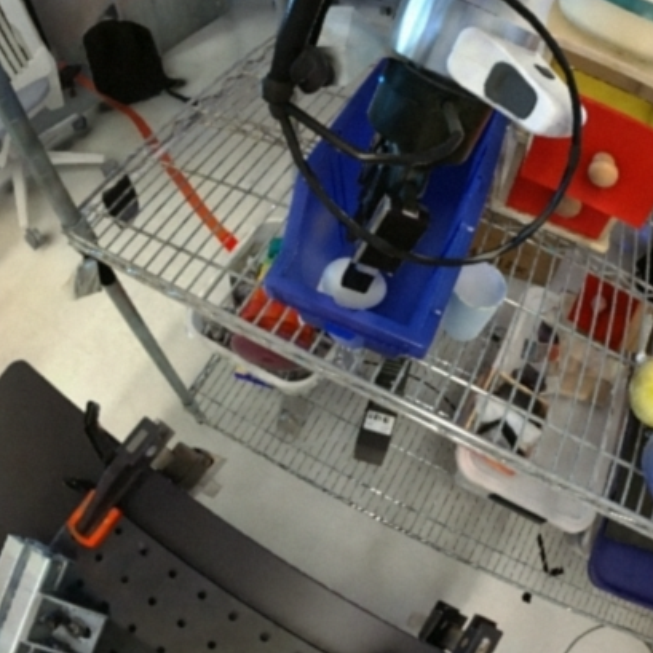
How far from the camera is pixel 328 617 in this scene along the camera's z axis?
11.06 inches

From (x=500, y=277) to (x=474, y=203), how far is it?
81mm

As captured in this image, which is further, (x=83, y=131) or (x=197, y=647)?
(x=83, y=131)

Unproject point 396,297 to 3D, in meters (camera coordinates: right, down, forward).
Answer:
(0.066, -0.027, 0.445)

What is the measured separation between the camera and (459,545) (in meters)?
0.977

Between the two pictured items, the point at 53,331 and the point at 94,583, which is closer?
the point at 94,583

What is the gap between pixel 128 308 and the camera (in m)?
0.651

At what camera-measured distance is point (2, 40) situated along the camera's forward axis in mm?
956

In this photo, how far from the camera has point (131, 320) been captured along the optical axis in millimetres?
673

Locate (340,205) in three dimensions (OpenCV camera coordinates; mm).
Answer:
(14, -112, 432)

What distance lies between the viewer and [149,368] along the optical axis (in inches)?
46.66

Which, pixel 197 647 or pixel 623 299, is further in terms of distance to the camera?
pixel 623 299

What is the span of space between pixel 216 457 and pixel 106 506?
4.49 inches

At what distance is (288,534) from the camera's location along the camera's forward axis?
3.245 feet

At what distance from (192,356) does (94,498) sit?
94.4 centimetres

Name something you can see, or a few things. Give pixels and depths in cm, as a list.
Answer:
- black backpack (125, 66): 162.8 cm
- long black box (383, 420): 86.9 cm

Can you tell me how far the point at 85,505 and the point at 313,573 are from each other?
0.787 metres

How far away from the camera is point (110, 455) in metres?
0.326
